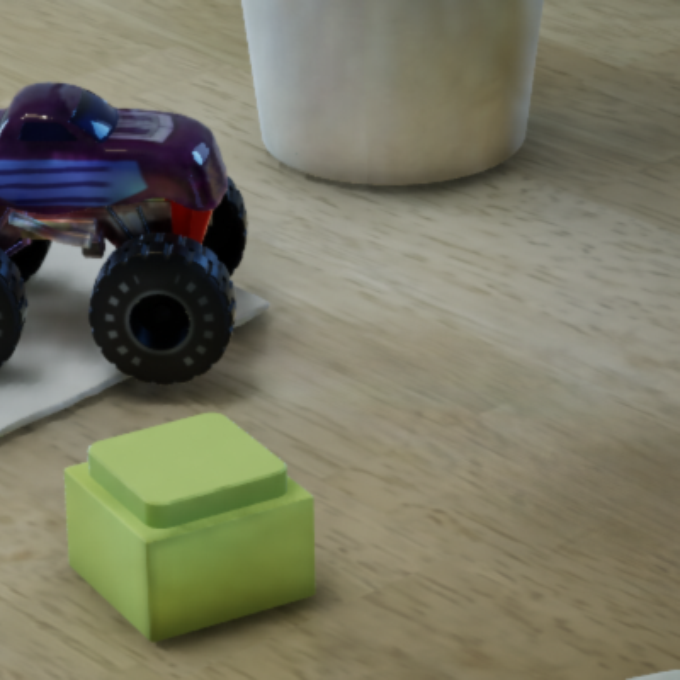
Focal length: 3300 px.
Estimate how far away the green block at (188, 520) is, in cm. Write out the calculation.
Physical size ≈ 3.7 cm
Opposite edges: (161, 425), (218, 623)
Size in the image = √((218 - 161)² + (623 - 425)²) = 206 px
Distance = focal length · physical size / size in the image = 3300 · 3.7 / 206 = 59.3 cm
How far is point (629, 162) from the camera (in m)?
0.729
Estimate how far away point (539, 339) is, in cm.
64.8
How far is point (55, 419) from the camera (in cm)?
62.4
